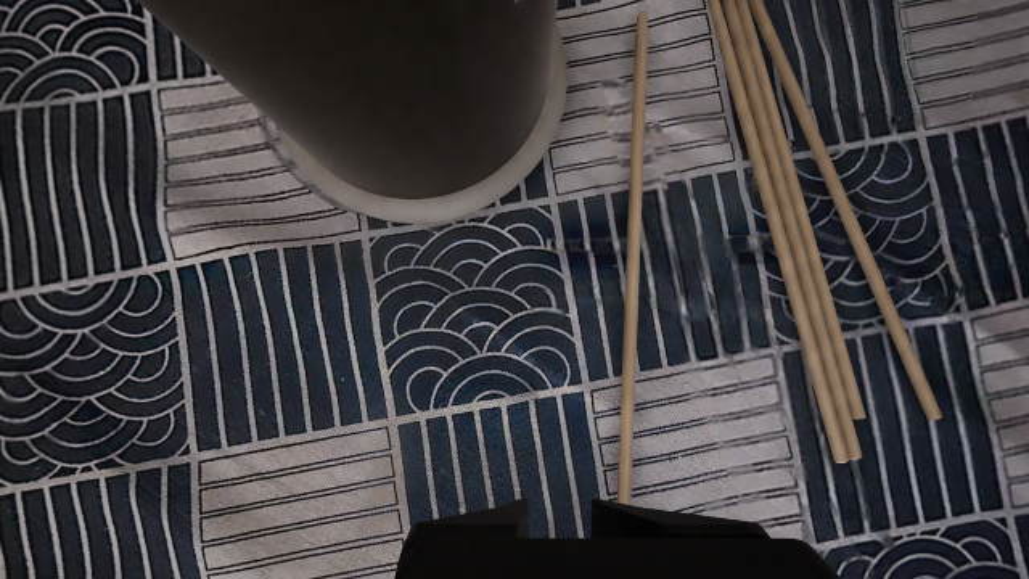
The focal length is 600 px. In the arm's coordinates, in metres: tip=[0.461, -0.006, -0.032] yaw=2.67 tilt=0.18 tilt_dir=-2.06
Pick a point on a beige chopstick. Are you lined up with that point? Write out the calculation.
Beige chopstick: at (631, 267)
Spot straight below the gripper: (547, 477)
Gap right in the image ≈ 0.032 m
Gap up in the image ≈ 0.082 m
Image right, in the arm's axes = (cos(yaw), sin(yaw)) = (cos(2.67), sin(2.67)) = (-0.891, 0.454)
Image up, in the arm's axes = (-sin(yaw), cos(yaw)) = (-0.454, -0.891)
Move = gap right · image right + gap up · image up = 0.032 · (-0.891, 0.454) + 0.082 · (-0.454, -0.891) = (-0.066, -0.059) m
New position = tip + move = (0.461, -0.006) + (-0.066, -0.059) = (0.395, -0.065) m
Length of the move = √((-0.066)² + (-0.059)²) = 0.089 m
Lined up (within 0.02 m)? 0.089 ≥ 0.02, so no
